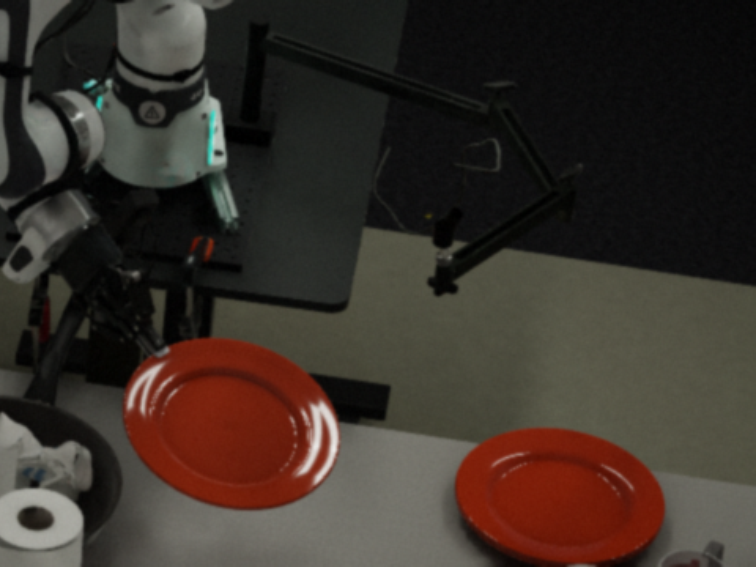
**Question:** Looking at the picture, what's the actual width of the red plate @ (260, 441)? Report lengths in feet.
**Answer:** The red plate @ (260, 441) is approximately 0.8 ft in width.

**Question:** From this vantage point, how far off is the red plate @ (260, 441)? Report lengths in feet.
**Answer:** From the look of it, the red plate @ (260, 441) is 14.6 ft from the camera.

